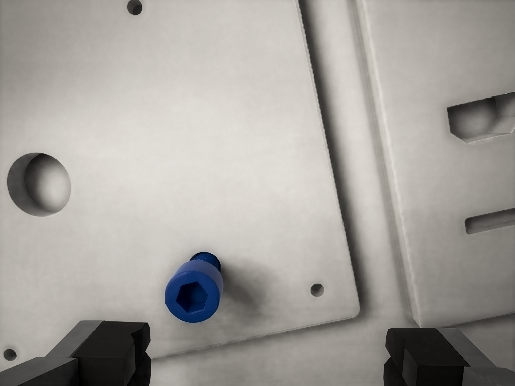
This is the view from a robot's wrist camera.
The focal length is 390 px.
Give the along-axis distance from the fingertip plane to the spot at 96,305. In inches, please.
0.7 in
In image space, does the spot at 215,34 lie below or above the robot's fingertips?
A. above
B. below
A
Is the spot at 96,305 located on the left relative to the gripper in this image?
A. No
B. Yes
B
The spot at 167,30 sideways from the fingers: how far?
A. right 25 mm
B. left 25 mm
B
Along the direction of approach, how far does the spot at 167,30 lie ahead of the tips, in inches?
0.7 in
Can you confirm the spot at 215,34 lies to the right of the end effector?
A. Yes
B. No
B
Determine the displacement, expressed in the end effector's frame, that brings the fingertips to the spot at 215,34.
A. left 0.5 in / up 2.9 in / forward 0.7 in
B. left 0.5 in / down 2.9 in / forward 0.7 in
A
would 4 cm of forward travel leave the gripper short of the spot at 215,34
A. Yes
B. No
B
